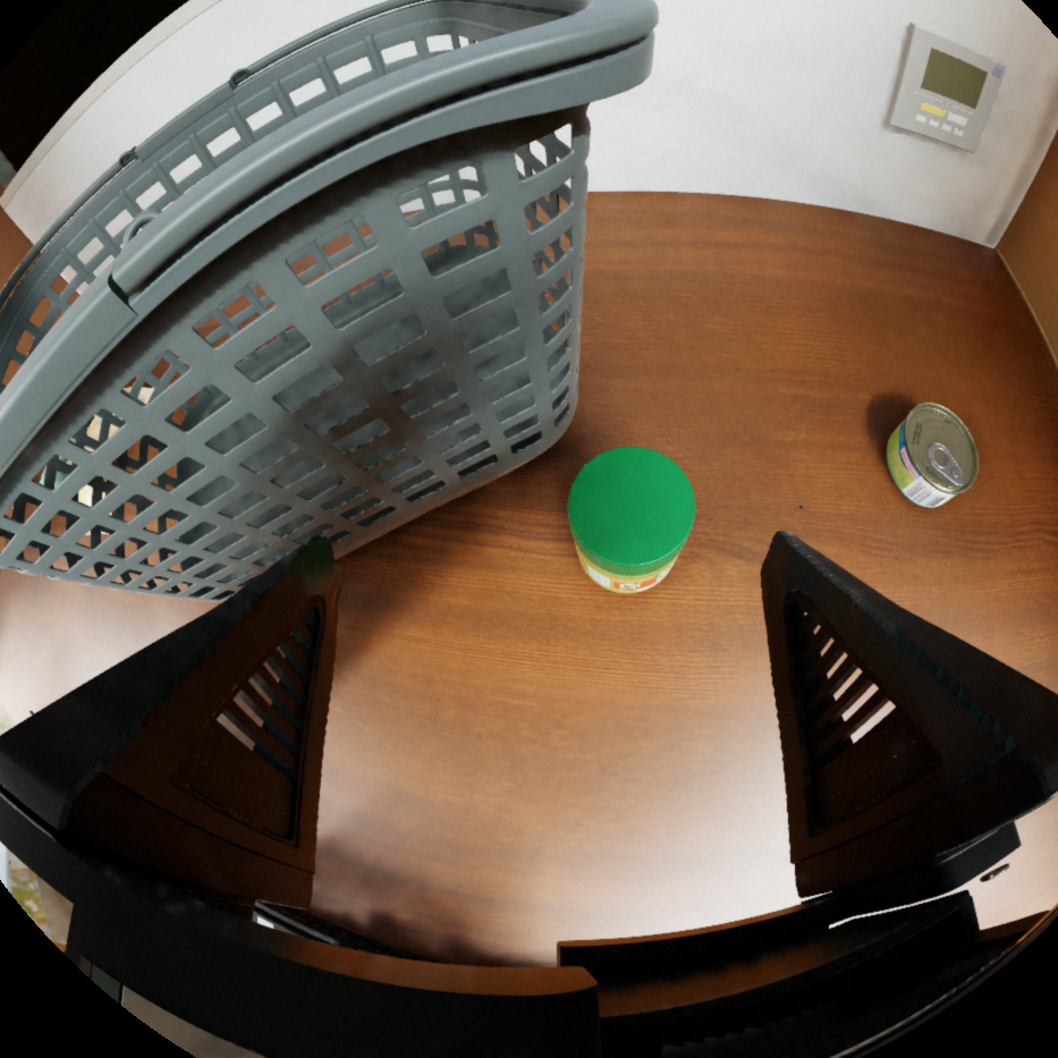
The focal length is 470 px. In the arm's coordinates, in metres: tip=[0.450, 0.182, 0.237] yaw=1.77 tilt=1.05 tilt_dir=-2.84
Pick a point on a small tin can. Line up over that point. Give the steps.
Small tin can: pixel (929, 448)
Spot straight below the gripper: (595, 633)
Error right in the image: about 0.258 m
Error up in the image: about 0.101 m
Image right, in the arm's axes = (cos(yaw), sin(yaw)) = (cos(1.77), sin(1.77)) = (-0.198, 0.980)
Image up, in the arm's axes = (-sin(yaw), cos(yaw)) = (-0.980, -0.198)
Move = error right * image right + error up * image up = 0.258 * (-0.198, 0.980) + 0.101 * (-0.980, -0.198) = (-0.150, 0.233) m
Goal = tip + move = (0.450, 0.182) + (-0.150, 0.233) = (0.300, 0.415) m
Distance to move = sqrt((-0.150)^2 + 0.233^2) = 0.277 m
Lined up already (within 0.02 m)? 0.277 >= 0.02, so no
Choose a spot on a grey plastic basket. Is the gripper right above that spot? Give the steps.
Grey plastic basket: pixel (416, 366)
Spot straight below the gripper: (595, 633)
Error right in the image: about -0.134 m
Error up in the image: about 0.205 m
Image right, in the arm's axes = (cos(yaw), sin(yaw)) = (cos(1.77), sin(1.77)) = (-0.198, 0.980)
Image up, in the arm's axes = (-sin(yaw), cos(yaw)) = (-0.980, -0.198)
Move = error right * image right + error up * image up = -0.134 * (-0.198, 0.980) + 0.205 * (-0.980, -0.198) = (-0.174, -0.172) m
Goal = tip + move = (0.450, 0.182) + (-0.174, -0.172) = (0.276, 0.010) m
Distance to move = sqrt((-0.174)^2 + (-0.172)^2) = 0.245 m
Lined up (within 0.02 m)? 0.245 >= 0.02, so no
